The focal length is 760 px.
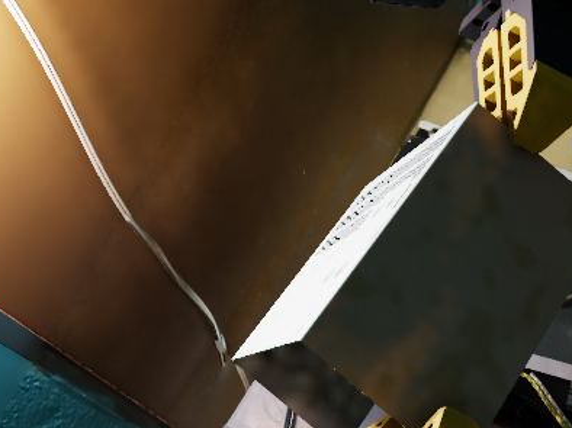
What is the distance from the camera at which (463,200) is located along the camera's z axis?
0.338 meters

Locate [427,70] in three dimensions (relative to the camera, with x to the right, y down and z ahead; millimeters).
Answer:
(222, -225, 1193)

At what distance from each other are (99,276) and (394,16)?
0.560 metres

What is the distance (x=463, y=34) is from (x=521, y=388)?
0.742 ft

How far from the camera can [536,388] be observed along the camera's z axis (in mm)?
481

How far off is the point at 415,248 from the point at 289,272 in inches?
27.61

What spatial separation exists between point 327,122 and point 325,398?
0.560 metres

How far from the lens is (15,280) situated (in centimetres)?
60.5

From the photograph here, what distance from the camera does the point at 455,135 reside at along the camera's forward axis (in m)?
0.345

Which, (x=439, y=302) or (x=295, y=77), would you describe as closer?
(x=439, y=302)

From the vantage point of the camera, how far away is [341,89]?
38.10 inches

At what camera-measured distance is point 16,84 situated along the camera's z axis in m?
0.539

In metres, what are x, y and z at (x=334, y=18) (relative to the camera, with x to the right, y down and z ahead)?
(0.057, -0.229, 0.889)

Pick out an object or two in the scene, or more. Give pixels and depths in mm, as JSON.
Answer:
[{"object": "slotted metal cover", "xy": [489, 228], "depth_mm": 339}]

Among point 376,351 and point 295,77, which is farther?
point 295,77

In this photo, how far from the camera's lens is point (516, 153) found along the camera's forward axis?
0.351 m

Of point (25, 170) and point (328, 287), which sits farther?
point (25, 170)

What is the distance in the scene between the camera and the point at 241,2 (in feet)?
2.386
